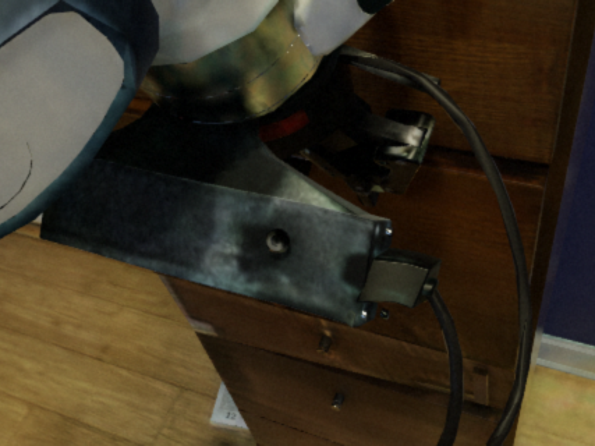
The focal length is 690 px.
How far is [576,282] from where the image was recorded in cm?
112.9

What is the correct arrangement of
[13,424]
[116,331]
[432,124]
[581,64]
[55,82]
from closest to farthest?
[55,82], [432,124], [581,64], [13,424], [116,331]

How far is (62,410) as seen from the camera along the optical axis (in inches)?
57.26

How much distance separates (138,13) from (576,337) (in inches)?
48.54

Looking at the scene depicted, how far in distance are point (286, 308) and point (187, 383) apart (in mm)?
880

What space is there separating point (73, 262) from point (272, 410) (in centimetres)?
96.6

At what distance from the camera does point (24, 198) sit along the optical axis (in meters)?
0.181

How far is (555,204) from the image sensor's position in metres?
0.437

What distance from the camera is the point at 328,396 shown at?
2.589 feet

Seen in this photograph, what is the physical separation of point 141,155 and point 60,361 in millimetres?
1386

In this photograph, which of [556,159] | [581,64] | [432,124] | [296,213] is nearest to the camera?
[296,213]

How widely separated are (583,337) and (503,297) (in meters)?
0.856

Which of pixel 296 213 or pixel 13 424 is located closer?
pixel 296 213

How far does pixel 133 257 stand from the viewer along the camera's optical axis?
26.7 centimetres

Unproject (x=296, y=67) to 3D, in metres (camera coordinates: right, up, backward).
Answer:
(-0.001, 0.056, -0.249)

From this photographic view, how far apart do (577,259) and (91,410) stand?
3.264ft

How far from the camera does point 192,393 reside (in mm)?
1428

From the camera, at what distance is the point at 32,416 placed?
1.458 metres

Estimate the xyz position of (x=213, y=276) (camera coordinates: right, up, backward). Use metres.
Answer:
(-0.031, -0.020, -0.255)

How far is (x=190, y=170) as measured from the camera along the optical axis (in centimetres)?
26.0

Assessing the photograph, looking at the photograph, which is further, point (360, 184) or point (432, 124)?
point (360, 184)

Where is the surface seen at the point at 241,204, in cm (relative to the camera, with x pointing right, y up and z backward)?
(-2.0, 0.7, -24.8)
